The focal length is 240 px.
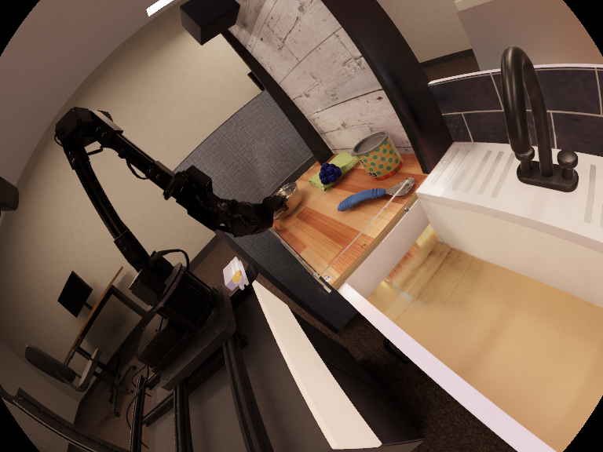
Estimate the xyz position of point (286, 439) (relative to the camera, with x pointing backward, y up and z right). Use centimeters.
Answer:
(-18.8, -23.4, -1.7)

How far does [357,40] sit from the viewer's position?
20.7cm

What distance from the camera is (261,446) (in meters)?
0.157

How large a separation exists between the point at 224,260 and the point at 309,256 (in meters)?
2.014

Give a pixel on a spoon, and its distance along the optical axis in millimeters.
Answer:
[351,201], 342 millimeters

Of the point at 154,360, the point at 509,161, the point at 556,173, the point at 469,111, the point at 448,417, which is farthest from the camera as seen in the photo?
the point at 448,417

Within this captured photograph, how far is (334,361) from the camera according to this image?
43.3cm

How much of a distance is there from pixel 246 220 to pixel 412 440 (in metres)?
0.505

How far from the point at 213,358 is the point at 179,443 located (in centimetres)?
16.6

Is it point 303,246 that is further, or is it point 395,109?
point 303,246

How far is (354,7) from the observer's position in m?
0.191

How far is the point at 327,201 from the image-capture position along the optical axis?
0.427 m

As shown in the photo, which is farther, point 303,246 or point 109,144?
point 303,246

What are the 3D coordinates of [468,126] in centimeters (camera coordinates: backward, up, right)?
(-25.2, 13.6, 22.9)

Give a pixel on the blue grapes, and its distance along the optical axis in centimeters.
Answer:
(334, 173), 43.5 centimeters

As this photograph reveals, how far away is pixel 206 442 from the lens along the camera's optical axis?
228 mm

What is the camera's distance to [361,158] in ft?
1.134

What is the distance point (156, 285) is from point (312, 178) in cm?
38.3

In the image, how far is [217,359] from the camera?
33.4 centimetres
